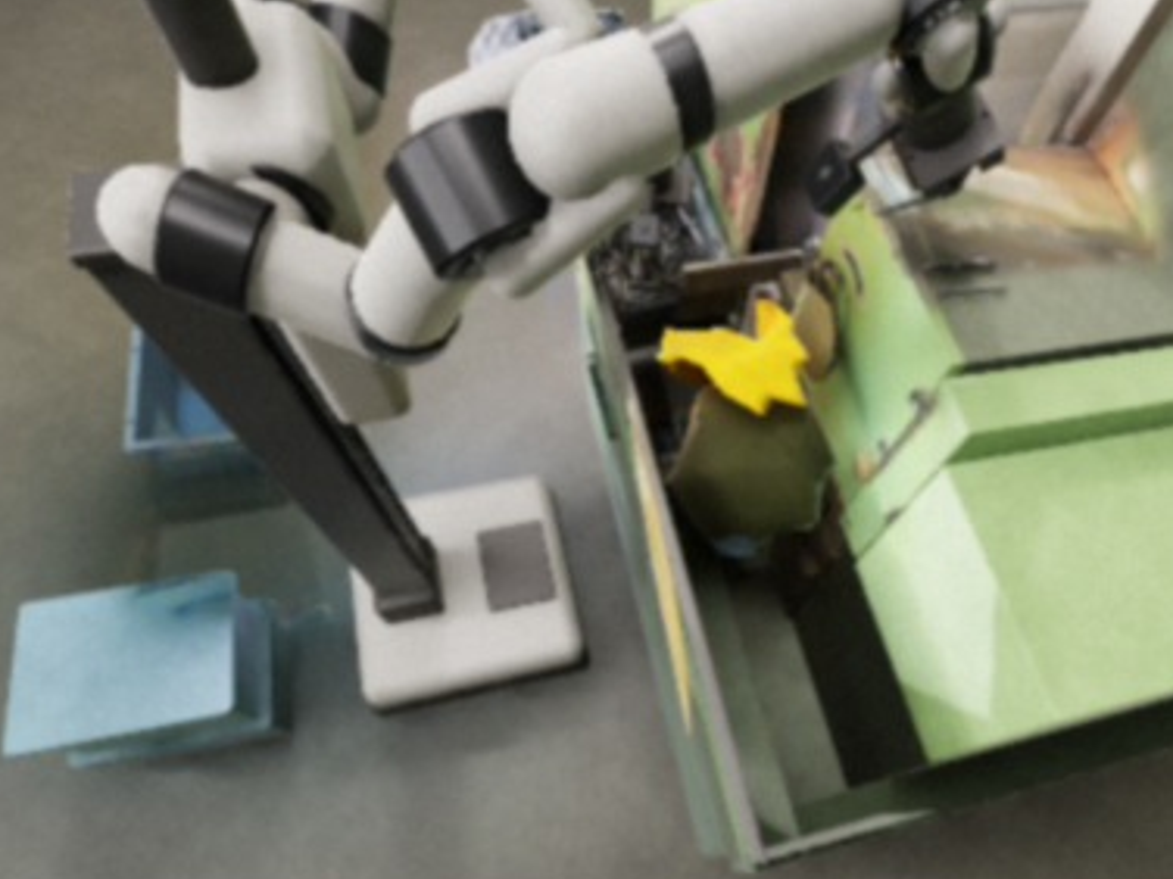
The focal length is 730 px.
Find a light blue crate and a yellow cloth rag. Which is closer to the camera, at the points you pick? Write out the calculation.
Light blue crate: at (70, 665), depth ≈ 136.2 cm
Yellow cloth rag: at (759, 381), depth ≈ 79.4 cm
Comparison: 79.4 < 136.2
Answer: yellow cloth rag
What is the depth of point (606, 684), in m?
1.77
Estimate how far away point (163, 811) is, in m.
1.58
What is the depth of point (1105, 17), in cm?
70.8
